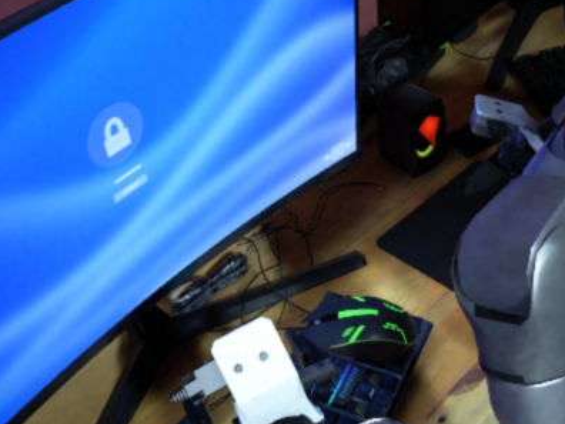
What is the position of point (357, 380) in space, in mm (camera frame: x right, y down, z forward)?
(78, 174, 837)

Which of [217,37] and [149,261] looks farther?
[149,261]

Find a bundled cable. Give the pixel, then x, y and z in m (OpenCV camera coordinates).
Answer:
(209, 287), at (-0.088, 0.091, 0.977)

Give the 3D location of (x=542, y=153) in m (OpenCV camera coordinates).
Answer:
(0.190, -0.043, 0.585)

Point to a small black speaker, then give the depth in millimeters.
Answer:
(403,136), 1063 millimeters

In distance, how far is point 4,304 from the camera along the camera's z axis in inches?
27.41

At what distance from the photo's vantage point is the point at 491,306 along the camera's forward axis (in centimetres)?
55.0

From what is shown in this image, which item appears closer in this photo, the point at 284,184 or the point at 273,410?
the point at 273,410

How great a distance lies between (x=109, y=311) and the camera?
813 millimetres

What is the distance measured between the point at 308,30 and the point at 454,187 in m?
0.350

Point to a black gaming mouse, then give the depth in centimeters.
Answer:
(380, 323), 83.2 centimeters

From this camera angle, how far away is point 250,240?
3.406 ft

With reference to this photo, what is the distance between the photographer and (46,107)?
0.642 metres

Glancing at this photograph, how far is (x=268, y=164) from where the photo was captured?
895mm

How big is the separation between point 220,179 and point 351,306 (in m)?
0.192

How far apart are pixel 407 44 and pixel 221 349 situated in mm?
861

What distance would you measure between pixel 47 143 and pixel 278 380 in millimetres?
272

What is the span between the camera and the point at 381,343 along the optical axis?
0.831 meters

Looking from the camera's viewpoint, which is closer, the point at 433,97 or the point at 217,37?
the point at 217,37

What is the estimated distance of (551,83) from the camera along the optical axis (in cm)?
118.1
